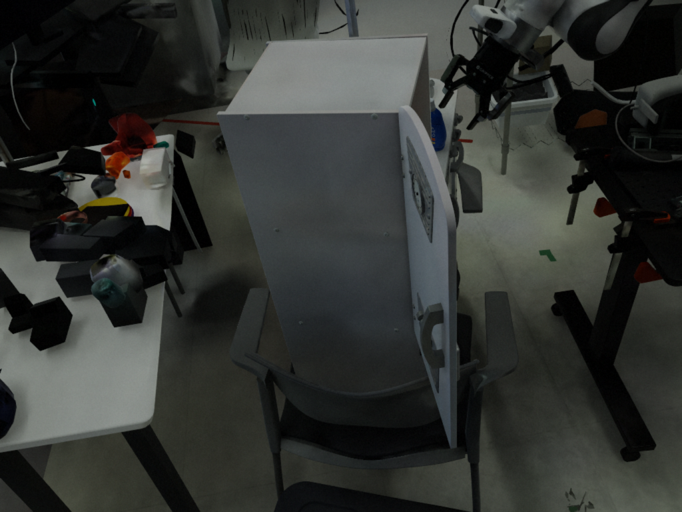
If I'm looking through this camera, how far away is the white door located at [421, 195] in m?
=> 0.76 metres
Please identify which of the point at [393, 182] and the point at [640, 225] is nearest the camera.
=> The point at [393, 182]
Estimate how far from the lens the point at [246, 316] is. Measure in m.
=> 1.43 metres
